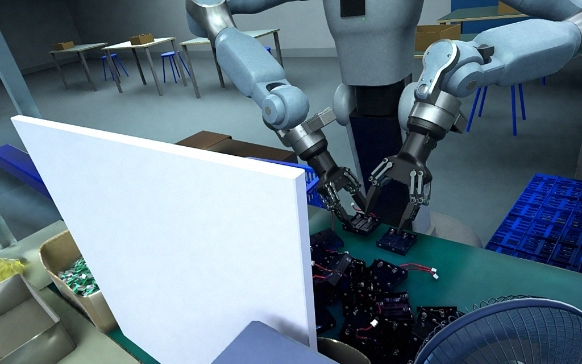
Q1. So which is further, the black battery holder located at (368, 222) or the piled battery holder located at (349, 272)? Answer in a sentence.
A1. Given the black battery holder located at (368, 222) and the piled battery holder located at (349, 272), the farther one from the lens is the black battery holder.

Q2. Check whether the point at (46, 254) lies at a greater depth than the point at (185, 336). (yes/no)
A2. yes

Q3. i need the depth for the point at (466, 232)
Answer in a sentence.
A3. The photo places the point at (466, 232) at a depth of 149.5 cm.

Q4. Report the depth value at the point at (167, 170). Answer in a sentence.
A4. The z-distance from the camera to the point at (167, 170) is 32.1 cm.

Q5. what is distance of the point at (555, 243) to the camera
Answer in a sentence.
A5. Relative to the camera, the point at (555, 243) sits at a depth of 118.5 cm.

Q6. How far apart, point to point, are the piled battery holder located at (349, 272) and the black battery holder located at (368, 222)? Answer in a sentence.
A6. In the real scene, the piled battery holder located at (349, 272) and the black battery holder located at (368, 222) are separated by 22.0 cm, point to point.

Q7. Which object lies further away from the lens, the point at (264, 80) or the point at (418, 119)? Answer in a sentence.
A7. Out of the point at (264, 80) and the point at (418, 119), the one further from the camera is the point at (264, 80).

